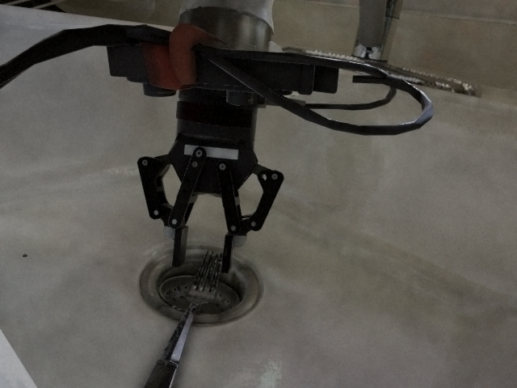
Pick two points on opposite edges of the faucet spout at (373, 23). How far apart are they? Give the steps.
Real size ≈ 2.7 cm
Edge pixels: (359, 23), (385, 24)
Size in pixels = √((385 - 359)² + (24 - 23)²) = 26 px
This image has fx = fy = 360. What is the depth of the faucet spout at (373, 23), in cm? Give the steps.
Depth = focal length × real size / size in pixels = 360 × 2.7 / 26 = 37.4 cm
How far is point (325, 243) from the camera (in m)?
0.427
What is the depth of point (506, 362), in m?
0.269
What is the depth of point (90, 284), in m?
0.313
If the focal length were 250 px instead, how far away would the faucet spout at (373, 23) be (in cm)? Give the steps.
Depth = focal length × real size / size in pixels = 250 × 2.7 / 26 = 26.0 cm
